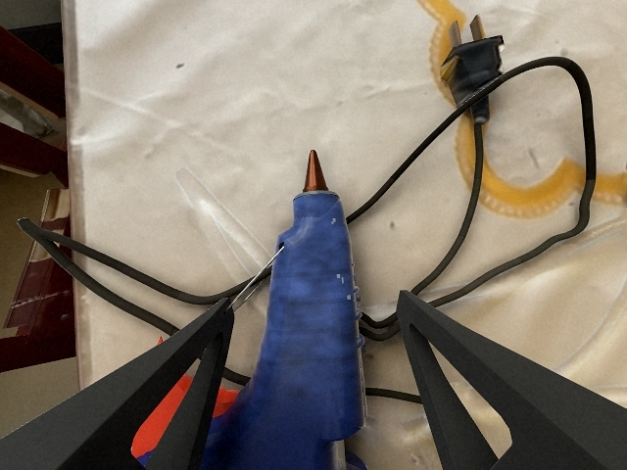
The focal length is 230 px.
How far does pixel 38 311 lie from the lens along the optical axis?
291 millimetres

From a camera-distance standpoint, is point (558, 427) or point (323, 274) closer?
point (558, 427)

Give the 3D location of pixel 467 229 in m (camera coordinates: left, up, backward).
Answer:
(-0.089, 0.003, -0.133)

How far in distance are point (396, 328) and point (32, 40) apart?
1609 millimetres

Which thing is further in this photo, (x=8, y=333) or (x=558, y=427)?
(x=8, y=333)

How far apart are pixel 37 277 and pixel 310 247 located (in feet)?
1.34

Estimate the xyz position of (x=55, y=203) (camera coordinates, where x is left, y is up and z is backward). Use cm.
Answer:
(36.7, 4.5, -32.9)

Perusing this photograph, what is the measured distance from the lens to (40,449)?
41 mm

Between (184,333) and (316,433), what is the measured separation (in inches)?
2.62

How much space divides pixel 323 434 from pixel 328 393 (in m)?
0.02

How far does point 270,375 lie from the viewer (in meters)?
0.10

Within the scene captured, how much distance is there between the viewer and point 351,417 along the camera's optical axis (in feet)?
0.31

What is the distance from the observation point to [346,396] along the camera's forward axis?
0.10m

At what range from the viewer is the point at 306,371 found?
0.10m

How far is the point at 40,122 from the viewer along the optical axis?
0.65 meters

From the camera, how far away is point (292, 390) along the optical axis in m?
0.10
